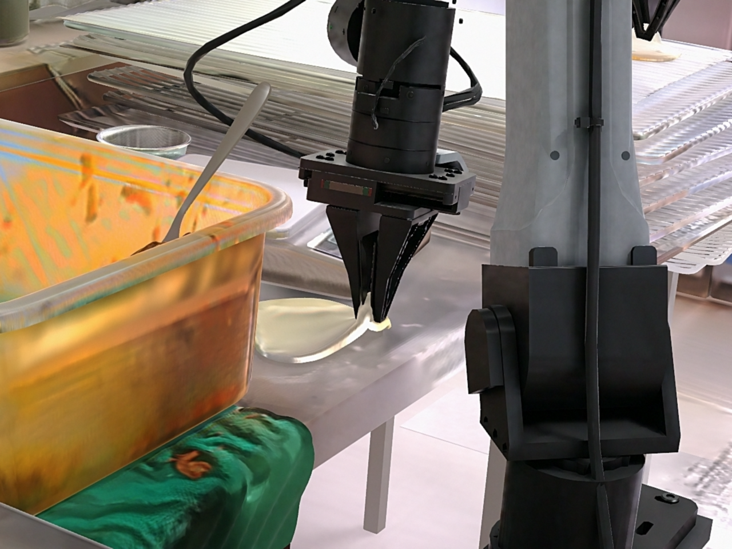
### How far off is the pale round disc at pixel (x=303, y=342) from whoever took this picture?
977 millimeters

### Depth to the wire tray at pixel (x=697, y=187), please.
1250 millimeters

### i need the depth for the grey metal utensil at pixel (x=238, y=127)
893 millimeters

